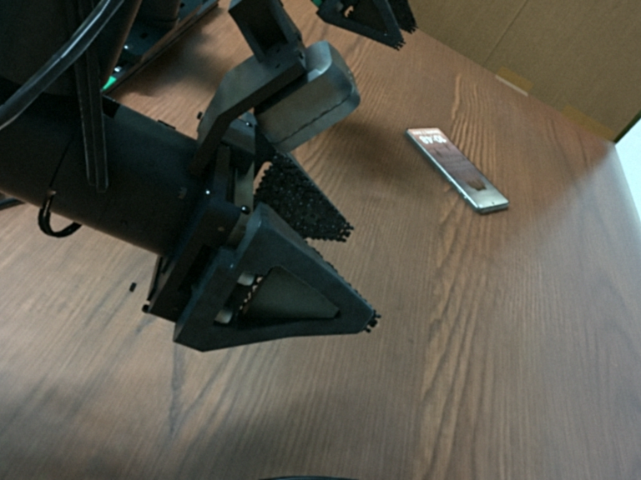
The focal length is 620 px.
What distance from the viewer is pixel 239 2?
0.265 metres

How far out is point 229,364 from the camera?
0.475 meters

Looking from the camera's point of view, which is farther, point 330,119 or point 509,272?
point 509,272

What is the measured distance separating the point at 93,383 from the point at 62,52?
0.299m

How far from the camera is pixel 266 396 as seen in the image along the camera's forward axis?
1.540 feet

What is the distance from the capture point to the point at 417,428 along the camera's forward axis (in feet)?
1.679

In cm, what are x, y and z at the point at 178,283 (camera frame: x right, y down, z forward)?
(-5.9, 1.8, 25.9)

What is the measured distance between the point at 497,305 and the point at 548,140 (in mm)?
544

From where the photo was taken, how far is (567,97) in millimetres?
1239

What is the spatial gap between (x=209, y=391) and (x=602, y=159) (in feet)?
3.223

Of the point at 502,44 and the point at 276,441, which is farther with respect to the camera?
the point at 502,44

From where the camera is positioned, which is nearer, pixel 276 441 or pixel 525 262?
pixel 276 441

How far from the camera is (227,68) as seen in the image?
786 mm

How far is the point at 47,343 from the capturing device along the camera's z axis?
1.384ft

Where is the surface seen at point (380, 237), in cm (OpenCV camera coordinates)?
(6.5, -0.3, 67.8)

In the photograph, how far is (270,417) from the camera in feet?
1.501

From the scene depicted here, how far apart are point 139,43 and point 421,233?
0.370 meters

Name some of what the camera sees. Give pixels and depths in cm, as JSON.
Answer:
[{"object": "phone", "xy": [461, 172], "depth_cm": 85.2}]
